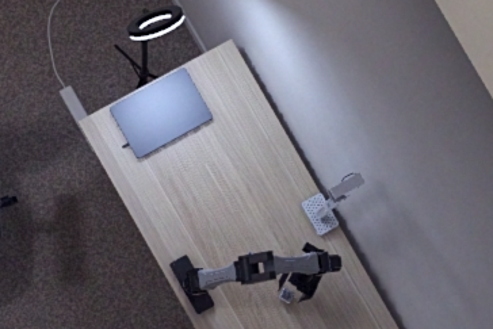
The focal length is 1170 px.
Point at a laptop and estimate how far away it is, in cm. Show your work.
Pixel: (152, 113)
Edge pixels: (123, 133), (199, 92)
Apparent size = √((199 - 123)² + (133 - 92)²) = 86 px
True size ≈ 29.8 cm
Depth = focal length · true size / apparent size = 1170 · 29.8 / 86 = 405.4 cm
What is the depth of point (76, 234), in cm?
468.9
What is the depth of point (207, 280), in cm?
377.4
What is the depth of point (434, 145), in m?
2.784
